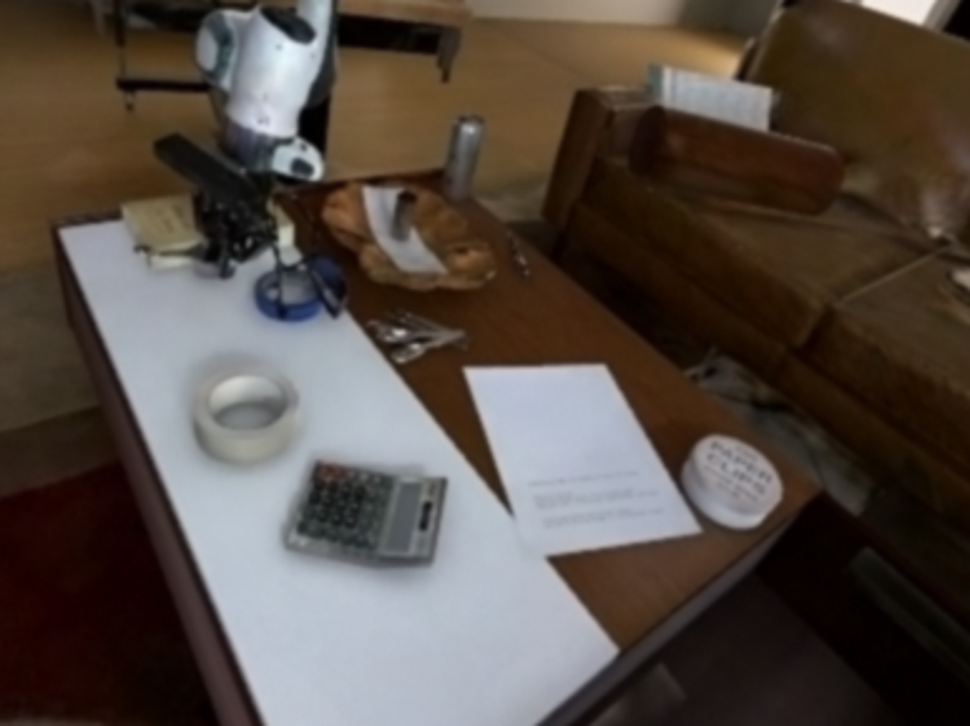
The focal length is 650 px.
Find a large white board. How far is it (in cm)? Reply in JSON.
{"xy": [456, 634], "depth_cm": 59.1}
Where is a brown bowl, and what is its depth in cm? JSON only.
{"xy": [478, 260], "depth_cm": 103.4}
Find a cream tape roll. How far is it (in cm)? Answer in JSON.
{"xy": [262, 450], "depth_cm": 68.0}
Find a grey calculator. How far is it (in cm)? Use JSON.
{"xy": [363, 536], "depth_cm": 63.0}
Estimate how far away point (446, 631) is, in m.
0.591
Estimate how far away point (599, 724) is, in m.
0.577
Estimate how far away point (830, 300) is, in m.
1.275
